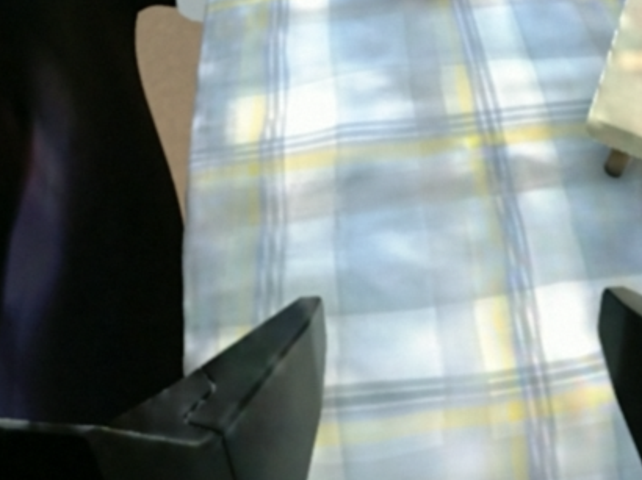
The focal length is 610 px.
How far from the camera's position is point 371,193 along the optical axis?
23.5 cm

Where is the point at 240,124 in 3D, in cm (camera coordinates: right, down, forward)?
(-3.6, -5.0, 26.1)

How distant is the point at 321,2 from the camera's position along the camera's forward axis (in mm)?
291

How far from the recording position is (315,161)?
0.245 m

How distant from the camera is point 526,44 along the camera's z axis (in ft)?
0.857

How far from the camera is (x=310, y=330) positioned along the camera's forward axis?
3.83 inches

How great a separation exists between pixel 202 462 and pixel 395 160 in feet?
0.639

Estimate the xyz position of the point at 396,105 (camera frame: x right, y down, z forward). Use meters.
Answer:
(0.031, -0.057, 0.253)

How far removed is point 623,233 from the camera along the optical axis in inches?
8.33

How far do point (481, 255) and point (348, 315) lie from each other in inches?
2.10

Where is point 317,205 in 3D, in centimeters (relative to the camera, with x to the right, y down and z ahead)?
(-0.2, -1.3, 23.6)

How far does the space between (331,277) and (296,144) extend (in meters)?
0.063

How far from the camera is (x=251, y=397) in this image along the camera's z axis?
0.072m

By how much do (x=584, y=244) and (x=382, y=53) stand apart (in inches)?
4.94

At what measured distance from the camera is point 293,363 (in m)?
0.088

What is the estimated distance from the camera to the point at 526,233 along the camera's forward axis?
21.8 cm

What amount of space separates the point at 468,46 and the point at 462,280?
11.8cm

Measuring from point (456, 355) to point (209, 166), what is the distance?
5.03 inches
